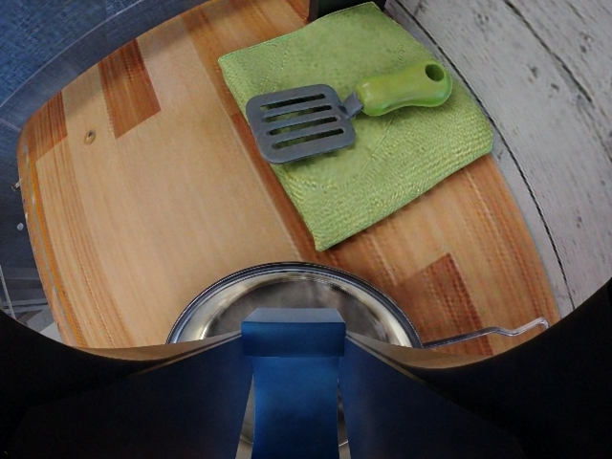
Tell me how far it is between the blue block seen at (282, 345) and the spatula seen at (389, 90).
10 cm
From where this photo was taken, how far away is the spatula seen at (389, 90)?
12 cm
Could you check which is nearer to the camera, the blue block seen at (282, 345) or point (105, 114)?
the blue block seen at (282, 345)
